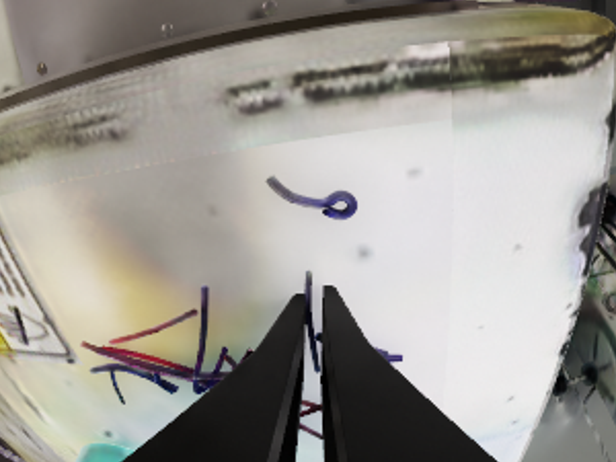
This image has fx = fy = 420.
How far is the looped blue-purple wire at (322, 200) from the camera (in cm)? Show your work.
Physical size: about 1.9 cm
Endpoints: (273, 190), (356, 208)
Size in pixels = sqrt((356 - 273)^2 + (208 - 190)^2) = 85 px
Depth = focal length * physical size / size in pixels = 420 * 1.9 / 85 = 9.4 cm
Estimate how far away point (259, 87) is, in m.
0.09
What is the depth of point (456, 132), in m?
0.09
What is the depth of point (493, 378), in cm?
12.8
